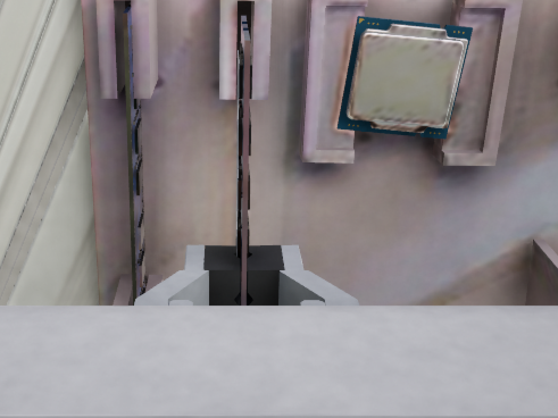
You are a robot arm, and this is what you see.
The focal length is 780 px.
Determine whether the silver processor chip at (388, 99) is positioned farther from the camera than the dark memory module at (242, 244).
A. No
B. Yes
B

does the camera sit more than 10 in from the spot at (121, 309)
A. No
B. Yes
A

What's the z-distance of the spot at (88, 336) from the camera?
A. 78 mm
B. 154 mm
B

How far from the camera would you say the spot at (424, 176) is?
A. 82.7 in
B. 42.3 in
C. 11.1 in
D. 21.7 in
C

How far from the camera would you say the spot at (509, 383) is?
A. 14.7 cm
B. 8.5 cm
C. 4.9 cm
A

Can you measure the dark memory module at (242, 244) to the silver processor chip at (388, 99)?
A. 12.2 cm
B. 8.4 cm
B

